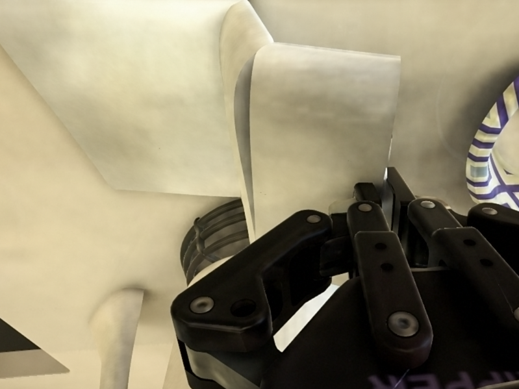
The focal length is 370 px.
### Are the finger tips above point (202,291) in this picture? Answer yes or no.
Yes.

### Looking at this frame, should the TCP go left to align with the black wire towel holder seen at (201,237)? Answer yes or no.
Yes.

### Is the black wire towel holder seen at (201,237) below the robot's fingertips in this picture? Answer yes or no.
Yes.

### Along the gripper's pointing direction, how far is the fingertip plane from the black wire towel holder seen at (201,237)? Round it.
That'd be 9 centimetres.

